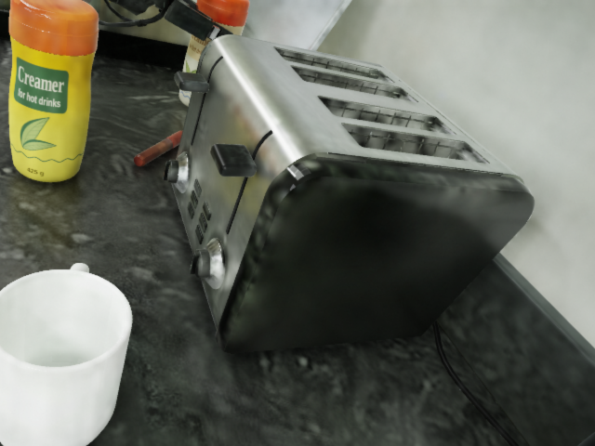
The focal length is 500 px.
Find the depth of the yellow creamer container at (43, 98). Report lengths in mm. Leave out the unit. 449
Compute the depth of the red marker at (167, 144) in camera coordinates. Report lengths in mm. Leave out the unit. 627
For this image, determine the depth of the silver toaster at (316, 156). Report lengths in mm. Leave out the unit. 333
Which one is farther, camera-wise: the white mug at (85, 328) or the spot at pixel (484, 262)? spot at pixel (484, 262)
I'd like the distance from the camera to the spot at pixel (309, 130). Report lengths in mm. Leave out the unit. 353
What's the camera's distance to the spot at pixel (24, 197)? Report lengths in mm. Leave out the unit. 480
Of the spot at pixel (463, 46) and the spot at pixel (356, 355), which one is farther from the camera? spot at pixel (463, 46)
Now determine: the spot at pixel (578, 188) or the spot at pixel (165, 194), which is farther from the camera? spot at pixel (165, 194)
